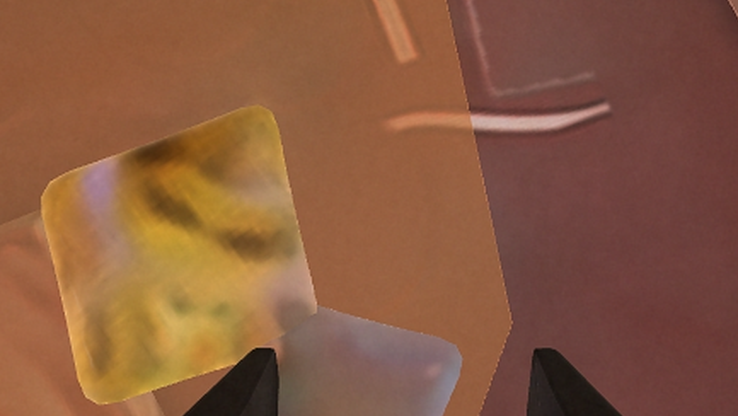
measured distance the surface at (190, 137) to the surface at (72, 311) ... 0.029 meters
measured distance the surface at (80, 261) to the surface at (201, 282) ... 0.017 meters
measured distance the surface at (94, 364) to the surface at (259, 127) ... 0.040 meters
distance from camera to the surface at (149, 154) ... 0.118 meters
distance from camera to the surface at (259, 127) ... 0.118 meters
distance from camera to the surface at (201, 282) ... 0.115 meters
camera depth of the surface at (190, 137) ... 0.119 meters
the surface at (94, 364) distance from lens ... 0.113 meters
